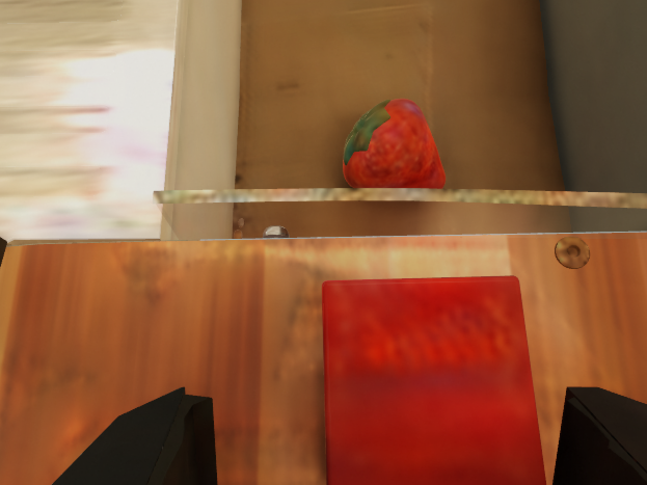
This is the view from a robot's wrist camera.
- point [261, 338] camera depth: 14.9 centimeters
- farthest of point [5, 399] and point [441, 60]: point [441, 60]
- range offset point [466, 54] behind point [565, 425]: 21.6 centimeters
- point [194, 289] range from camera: 15.3 centimeters
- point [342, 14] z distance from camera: 31.0 centimeters
